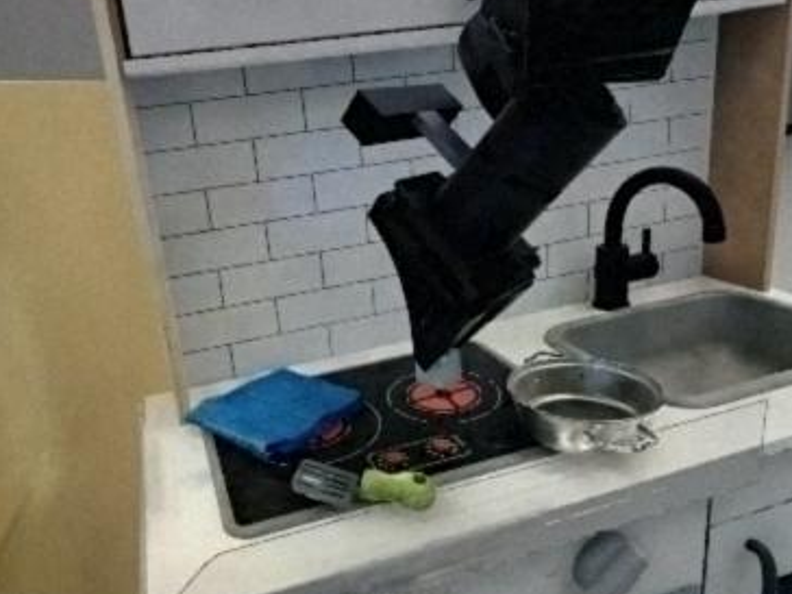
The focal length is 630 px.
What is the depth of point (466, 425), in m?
0.473
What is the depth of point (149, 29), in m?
0.448
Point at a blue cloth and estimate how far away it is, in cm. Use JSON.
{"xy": [266, 407], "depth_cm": 51.7}
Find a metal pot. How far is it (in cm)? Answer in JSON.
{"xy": [588, 407], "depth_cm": 47.4}
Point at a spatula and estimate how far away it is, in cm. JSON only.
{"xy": [377, 488], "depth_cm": 39.1}
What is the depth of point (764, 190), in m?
0.637
